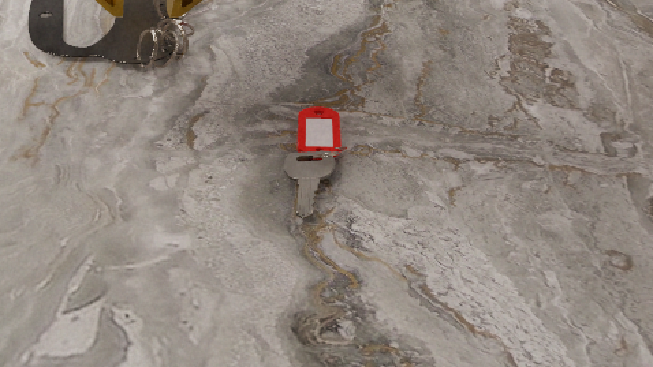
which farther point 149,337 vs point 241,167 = point 241,167
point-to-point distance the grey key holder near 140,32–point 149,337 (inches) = 10
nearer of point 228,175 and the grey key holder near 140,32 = point 228,175
